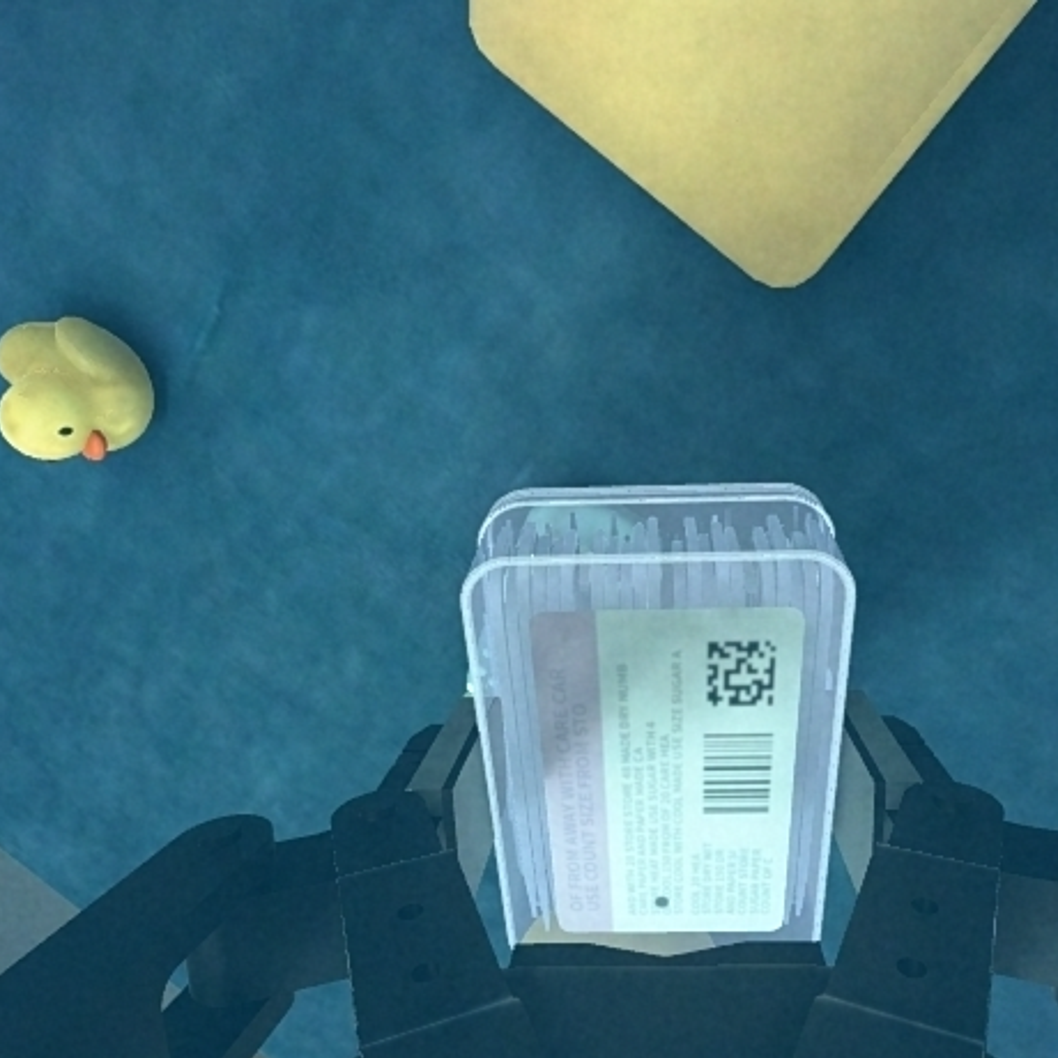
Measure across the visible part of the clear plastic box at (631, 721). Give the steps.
Actual size: about 5.7 cm
Edges: (478, 725), (843, 716)
Size in pixels = sqrt((843 - 478)^2 + (725 - 716)^2) = 365 px
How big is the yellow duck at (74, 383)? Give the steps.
Actual size: about 3.4 cm
Edges: (72, 317), (77, 452)
Size in pixels = sqrt((77 - 72)^2 + (452 - 317)^2) = 135 px
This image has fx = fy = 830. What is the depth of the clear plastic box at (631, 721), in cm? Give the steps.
Depth = focal length * actual size / size in pixels = 830 * 5.7 / 365 = 13.0 cm
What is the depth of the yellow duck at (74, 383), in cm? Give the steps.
Depth = focal length * actual size / size in pixels = 830 * 3.4 / 135 = 20.9 cm
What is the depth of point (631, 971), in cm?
7.9
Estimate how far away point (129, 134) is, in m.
0.195
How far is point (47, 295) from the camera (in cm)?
22.7
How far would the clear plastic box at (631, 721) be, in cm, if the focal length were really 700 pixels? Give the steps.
Depth = focal length * actual size / size in pixels = 700 * 5.7 / 365 = 10.9 cm
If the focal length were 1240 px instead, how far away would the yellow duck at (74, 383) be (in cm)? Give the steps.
Depth = focal length * actual size / size in pixels = 1240 * 3.4 / 135 = 31.2 cm
